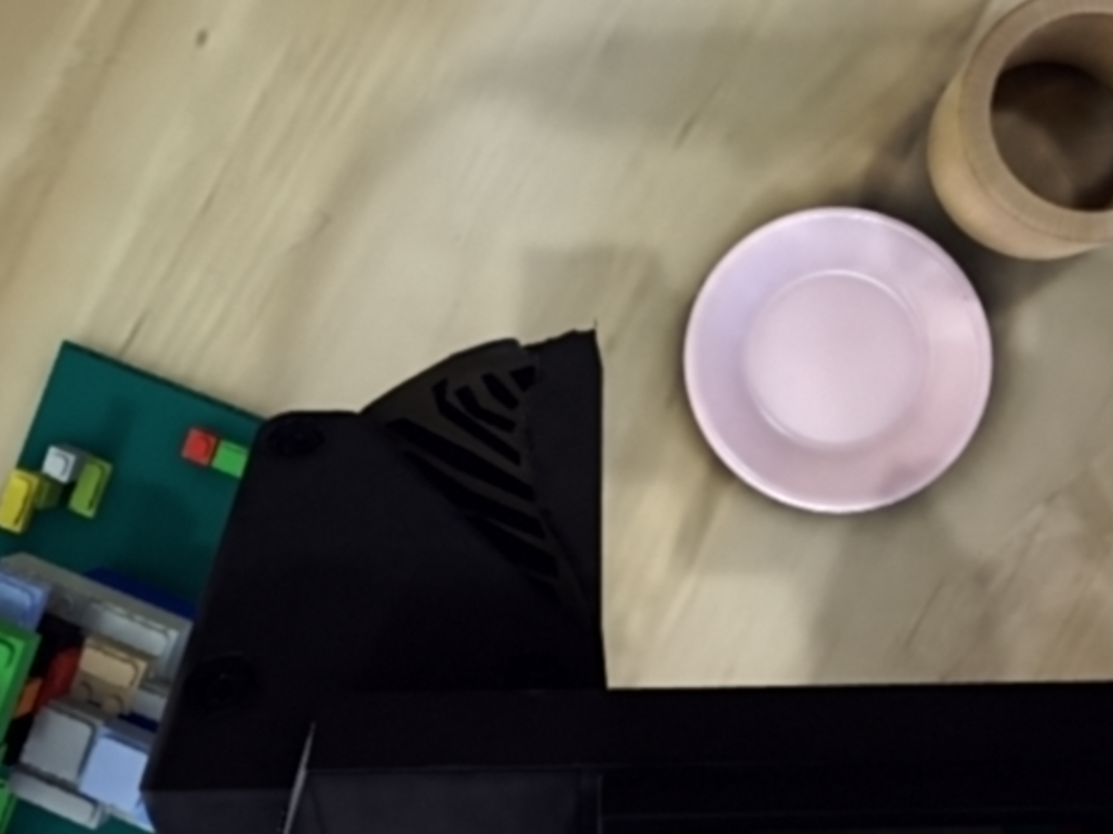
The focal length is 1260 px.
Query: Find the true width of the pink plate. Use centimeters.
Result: 8.0 cm.
